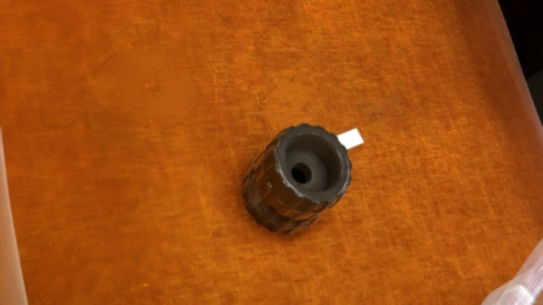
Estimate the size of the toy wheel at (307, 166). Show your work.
Actual size ~ 6.4 cm
Edge pixels: (270, 204), (337, 137)
Size in pixels = sqrt((337 - 270)**2 + (204 - 137)**2) = 95 px
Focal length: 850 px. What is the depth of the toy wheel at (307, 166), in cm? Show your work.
Depth = focal length * actual size / size in pixels = 850 * 6.4 / 95 = 57.3 cm
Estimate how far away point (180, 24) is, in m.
0.633
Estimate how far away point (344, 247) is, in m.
0.612
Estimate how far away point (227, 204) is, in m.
0.589
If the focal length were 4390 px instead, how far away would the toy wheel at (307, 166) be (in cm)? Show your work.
Depth = focal length * actual size / size in pixels = 4390 * 6.4 / 95 = 295.7 cm
